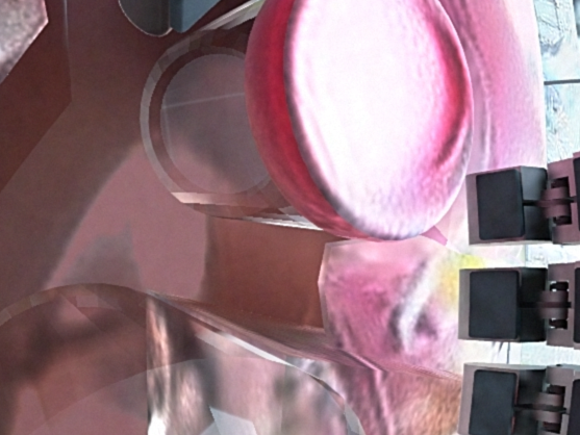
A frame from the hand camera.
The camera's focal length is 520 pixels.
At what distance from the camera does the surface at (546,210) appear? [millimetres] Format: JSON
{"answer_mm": 159}
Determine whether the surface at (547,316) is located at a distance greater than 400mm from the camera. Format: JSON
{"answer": false}
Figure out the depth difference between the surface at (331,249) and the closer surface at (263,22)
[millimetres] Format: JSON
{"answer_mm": 71}
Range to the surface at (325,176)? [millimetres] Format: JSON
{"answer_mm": 122}
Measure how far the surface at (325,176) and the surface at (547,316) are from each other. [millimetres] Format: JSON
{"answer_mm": 93}
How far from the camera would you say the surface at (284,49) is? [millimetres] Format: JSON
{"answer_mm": 114}
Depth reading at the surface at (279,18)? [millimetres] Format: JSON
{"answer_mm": 116}
